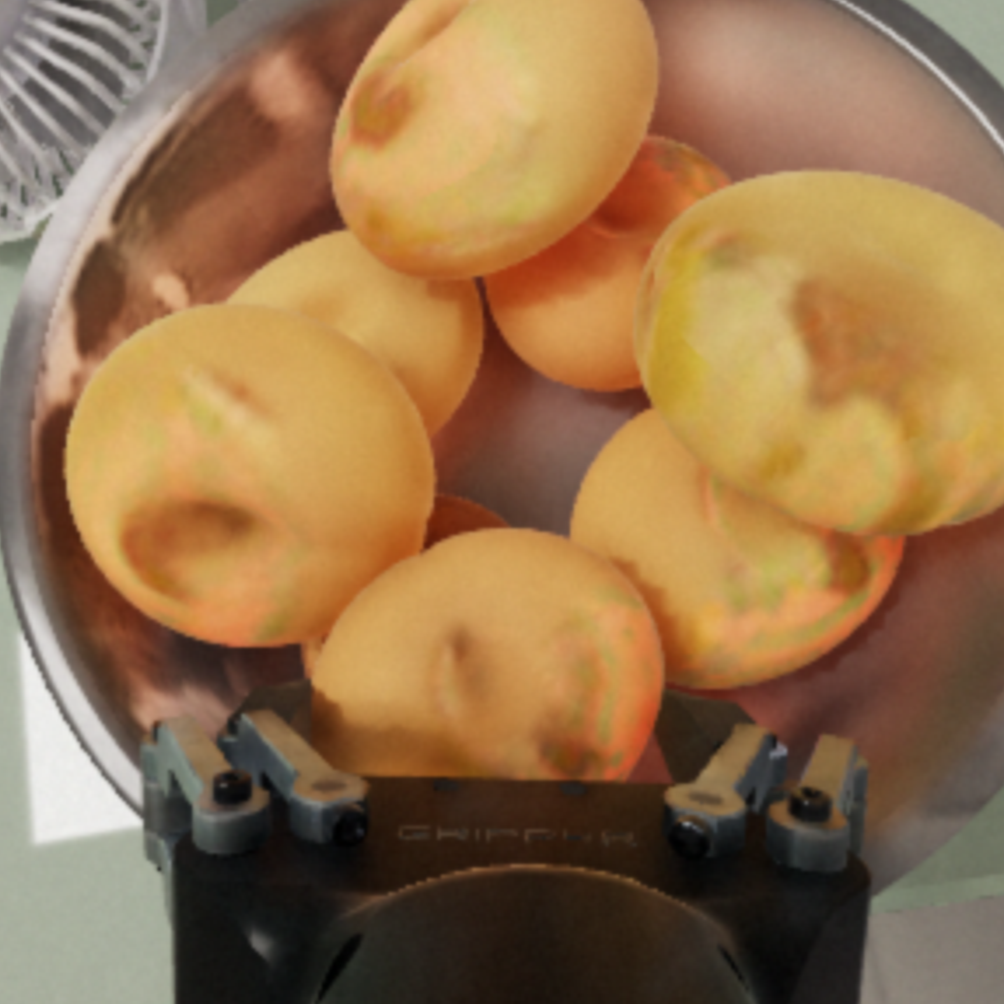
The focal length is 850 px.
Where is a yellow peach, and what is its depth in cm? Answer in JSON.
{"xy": [264, 474], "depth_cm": 18.2}
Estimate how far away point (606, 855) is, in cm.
11.3
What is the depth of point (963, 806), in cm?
17.2
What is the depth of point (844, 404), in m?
0.161
